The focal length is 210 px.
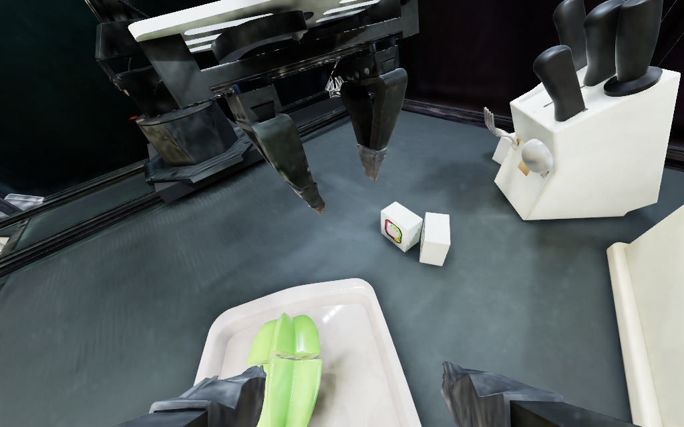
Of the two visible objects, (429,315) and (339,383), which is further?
(429,315)

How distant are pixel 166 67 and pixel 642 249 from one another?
329mm

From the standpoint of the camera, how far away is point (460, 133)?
386 mm

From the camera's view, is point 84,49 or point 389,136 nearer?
point 389,136

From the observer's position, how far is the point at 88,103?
0.388 metres

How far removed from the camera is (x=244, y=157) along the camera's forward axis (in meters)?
0.364

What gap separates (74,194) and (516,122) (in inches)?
29.04

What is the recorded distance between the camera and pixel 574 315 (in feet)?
0.535

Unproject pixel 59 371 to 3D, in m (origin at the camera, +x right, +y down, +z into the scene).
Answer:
(-0.254, 0.142, 0.188)

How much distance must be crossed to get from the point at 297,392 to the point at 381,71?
205 mm

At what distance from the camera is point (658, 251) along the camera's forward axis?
15.1 cm

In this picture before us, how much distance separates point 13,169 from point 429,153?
719 millimetres

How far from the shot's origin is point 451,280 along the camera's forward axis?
0.643 ft

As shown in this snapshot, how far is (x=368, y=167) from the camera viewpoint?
0.602 ft

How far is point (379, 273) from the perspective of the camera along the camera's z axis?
0.211 meters

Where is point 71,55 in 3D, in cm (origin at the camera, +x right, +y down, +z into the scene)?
(-46.4, -27.3, 35.8)

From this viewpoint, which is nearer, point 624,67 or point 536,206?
point 624,67
